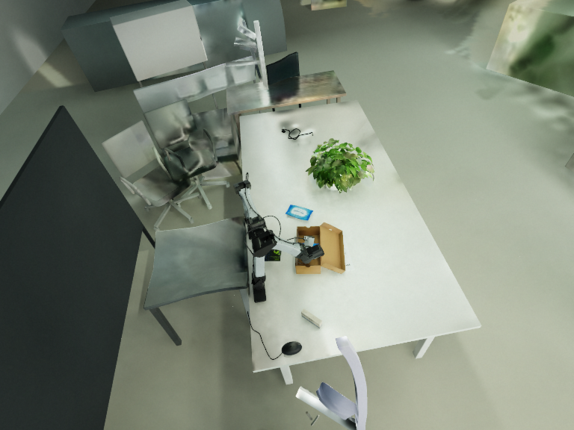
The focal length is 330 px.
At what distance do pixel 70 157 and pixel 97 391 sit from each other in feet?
3.707

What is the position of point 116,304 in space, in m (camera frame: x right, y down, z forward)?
(-0.942, 0.497, 1.804)

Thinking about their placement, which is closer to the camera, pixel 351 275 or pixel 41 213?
pixel 41 213

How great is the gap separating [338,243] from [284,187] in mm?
663

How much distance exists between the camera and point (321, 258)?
191.5 centimetres

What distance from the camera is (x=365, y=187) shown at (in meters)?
2.388

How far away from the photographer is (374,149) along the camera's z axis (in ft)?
8.745

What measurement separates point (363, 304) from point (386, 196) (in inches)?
33.71

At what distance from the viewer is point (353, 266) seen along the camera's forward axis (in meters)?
1.960

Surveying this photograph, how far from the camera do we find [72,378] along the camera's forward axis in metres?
1.370

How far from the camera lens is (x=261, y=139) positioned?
291.4 cm

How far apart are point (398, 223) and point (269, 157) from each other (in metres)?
1.190

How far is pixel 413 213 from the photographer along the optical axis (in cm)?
218.7

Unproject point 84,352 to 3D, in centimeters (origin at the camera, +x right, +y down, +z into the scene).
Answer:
(-91.1, 62.2, 147.4)

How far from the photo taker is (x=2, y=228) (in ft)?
3.786

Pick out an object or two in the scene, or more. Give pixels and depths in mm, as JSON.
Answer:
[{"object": "green plant", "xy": [328, 167], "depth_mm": 2166}, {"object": "blue wet wipes pack", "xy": [301, 213], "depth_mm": 2245}]

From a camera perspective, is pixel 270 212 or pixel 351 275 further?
pixel 270 212

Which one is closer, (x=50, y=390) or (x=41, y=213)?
(x=50, y=390)
